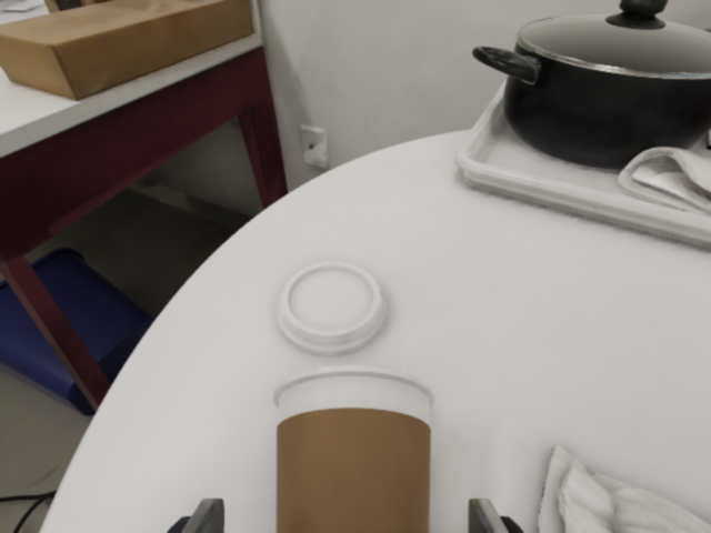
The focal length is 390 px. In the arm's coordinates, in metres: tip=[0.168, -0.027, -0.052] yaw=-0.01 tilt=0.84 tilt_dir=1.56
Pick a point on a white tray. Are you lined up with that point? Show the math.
White tray: at (488, 157)
Where the gripper would land if it went straight down: (347, 503)
Gap right in the picture: about 0.167 m
Gap up in the picture: about 0.398 m
Picture right, in the arm's axes = (cos(yaw), sin(yaw)) = (cos(-0.01), sin(-0.01)) = (1.000, -0.010)
Picture up, in the arm's axes = (-sin(yaw), cos(yaw)) = (0.010, 1.000)
Move = gap right * picture right + gap up * picture up = 0.167 * (1.000, -0.010) + 0.398 * (0.010, 1.000) = (0.171, 0.396) m
Target = tip + move = (0.168, -0.027) + (0.171, 0.396) = (0.339, 0.369) m
Length of the move = sqrt(0.171^2 + 0.396^2) = 0.431 m
Lined up (within 0.02 m)? 0.431 >= 0.02, so no
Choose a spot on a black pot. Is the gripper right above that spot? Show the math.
Black pot: at (592, 116)
Where the gripper would land if it went straight down: (347, 503)
Gap right in the picture: about 0.255 m
Gap up in the picture: about 0.365 m
Picture right, in the arm's axes = (cos(yaw), sin(yaw)) = (cos(-0.01), sin(-0.01)) = (1.000, -0.010)
Picture up, in the arm's axes = (-sin(yaw), cos(yaw)) = (0.010, 1.000)
Move = gap right * picture right + gap up * picture up = 0.255 * (1.000, -0.010) + 0.365 * (0.010, 1.000) = (0.259, 0.362) m
Target = tip + move = (0.168, -0.027) + (0.259, 0.362) = (0.427, 0.335) m
Length of the move = sqrt(0.259^2 + 0.362^2) = 0.445 m
Lined up (within 0.02 m)? 0.445 >= 0.02, so no
